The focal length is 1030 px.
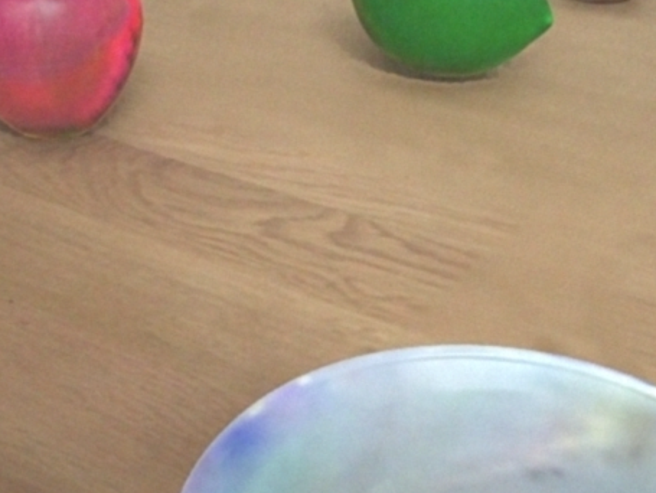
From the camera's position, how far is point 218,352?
28.8 centimetres

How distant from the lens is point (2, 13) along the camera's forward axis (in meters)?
0.353

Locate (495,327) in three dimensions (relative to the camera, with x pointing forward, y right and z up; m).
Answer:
(0.303, 0.049, -0.024)

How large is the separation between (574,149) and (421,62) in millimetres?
80

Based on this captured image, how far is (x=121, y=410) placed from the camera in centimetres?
26.5

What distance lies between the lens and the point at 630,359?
0.961 ft

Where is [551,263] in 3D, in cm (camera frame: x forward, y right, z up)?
(33.6, 7.2, -0.5)

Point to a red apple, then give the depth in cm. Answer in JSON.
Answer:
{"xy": [54, 12], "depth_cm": 35.5}

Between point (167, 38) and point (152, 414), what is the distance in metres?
0.281

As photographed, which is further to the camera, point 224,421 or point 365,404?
point 224,421

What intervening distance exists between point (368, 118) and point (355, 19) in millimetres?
124

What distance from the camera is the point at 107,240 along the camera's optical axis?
337 mm

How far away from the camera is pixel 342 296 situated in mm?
314

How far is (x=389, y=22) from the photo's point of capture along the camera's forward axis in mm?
439

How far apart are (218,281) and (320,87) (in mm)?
162

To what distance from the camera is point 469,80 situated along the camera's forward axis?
1.536 ft

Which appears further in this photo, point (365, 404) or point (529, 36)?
point (529, 36)

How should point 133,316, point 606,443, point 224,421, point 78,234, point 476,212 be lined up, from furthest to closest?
point 476,212 → point 78,234 → point 133,316 → point 224,421 → point 606,443
